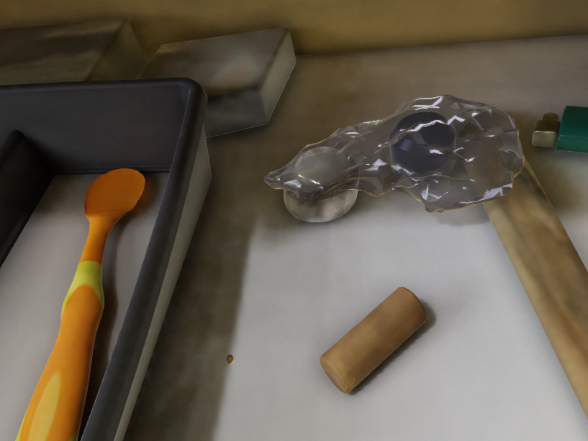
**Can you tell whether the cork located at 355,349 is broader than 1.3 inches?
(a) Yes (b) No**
b

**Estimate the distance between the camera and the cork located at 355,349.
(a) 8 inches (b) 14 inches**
a

